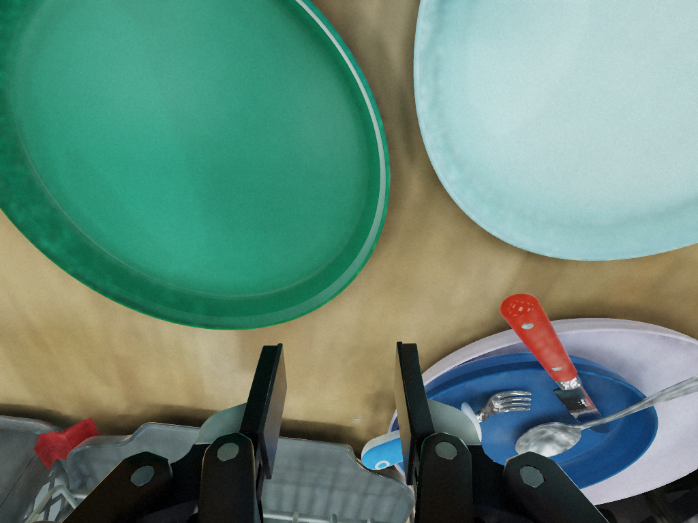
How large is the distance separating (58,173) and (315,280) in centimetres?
14.0

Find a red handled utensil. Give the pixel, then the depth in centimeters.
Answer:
(514,307), 17.4 centimeters

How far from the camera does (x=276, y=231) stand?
204mm

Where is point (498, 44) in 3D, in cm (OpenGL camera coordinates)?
(5.8, 8.4, -14.7)

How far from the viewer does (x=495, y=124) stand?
16.5cm

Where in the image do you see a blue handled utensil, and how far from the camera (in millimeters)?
(386, 446), 259 millimeters

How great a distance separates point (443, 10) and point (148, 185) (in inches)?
6.09

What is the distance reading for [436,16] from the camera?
14.1cm

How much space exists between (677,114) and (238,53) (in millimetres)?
184

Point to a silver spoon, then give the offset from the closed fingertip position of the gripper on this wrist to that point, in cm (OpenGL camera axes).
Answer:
(547, 437), offset (16.0, -10.3, -16.2)

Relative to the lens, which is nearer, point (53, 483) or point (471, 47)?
point (471, 47)

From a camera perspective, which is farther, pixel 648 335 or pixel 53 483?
pixel 53 483

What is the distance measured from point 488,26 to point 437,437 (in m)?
0.145

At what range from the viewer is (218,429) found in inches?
4.15

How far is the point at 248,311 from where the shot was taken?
22.8cm

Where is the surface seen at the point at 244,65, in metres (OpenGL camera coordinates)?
(-0.043, 0.080, -0.156)

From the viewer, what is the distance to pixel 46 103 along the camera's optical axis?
0.553ft

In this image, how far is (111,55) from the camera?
0.156 m

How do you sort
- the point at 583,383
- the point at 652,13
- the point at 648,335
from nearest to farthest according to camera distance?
the point at 652,13 → the point at 648,335 → the point at 583,383

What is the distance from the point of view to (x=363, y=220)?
19.4 centimetres
